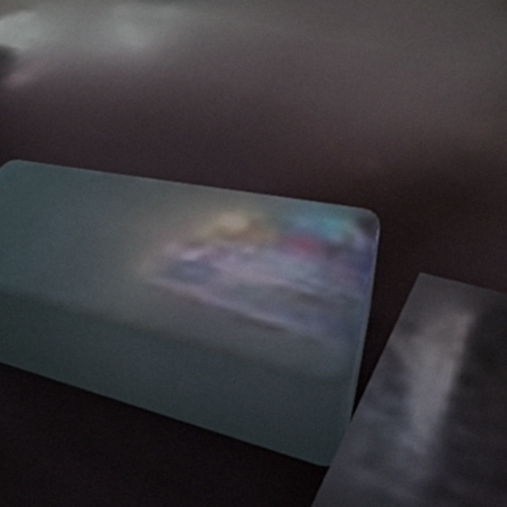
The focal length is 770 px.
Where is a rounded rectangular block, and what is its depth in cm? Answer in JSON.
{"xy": [133, 319], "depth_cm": 28.8}
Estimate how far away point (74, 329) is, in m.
0.304
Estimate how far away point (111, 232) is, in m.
0.322
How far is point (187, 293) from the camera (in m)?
0.294
